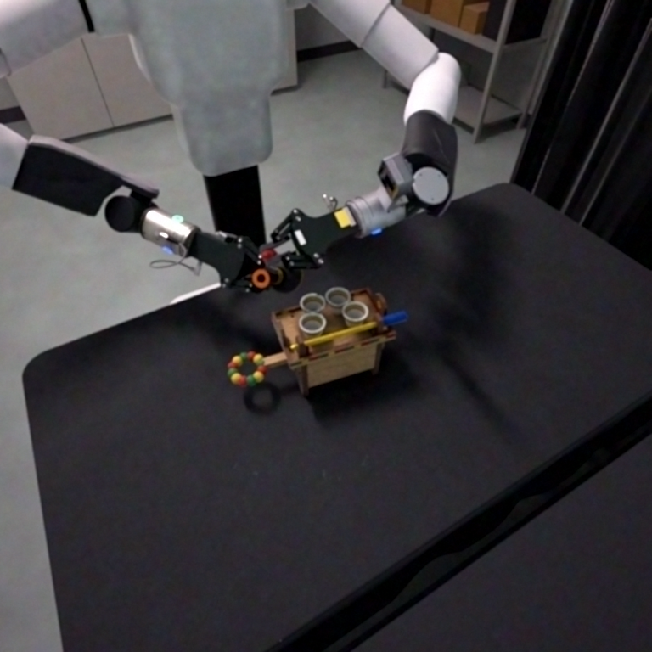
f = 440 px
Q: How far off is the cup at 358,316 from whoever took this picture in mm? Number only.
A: 706
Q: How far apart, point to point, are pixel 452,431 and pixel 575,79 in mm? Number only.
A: 1199
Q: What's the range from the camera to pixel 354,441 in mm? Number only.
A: 690
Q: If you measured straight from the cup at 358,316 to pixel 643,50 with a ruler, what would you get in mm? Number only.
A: 997
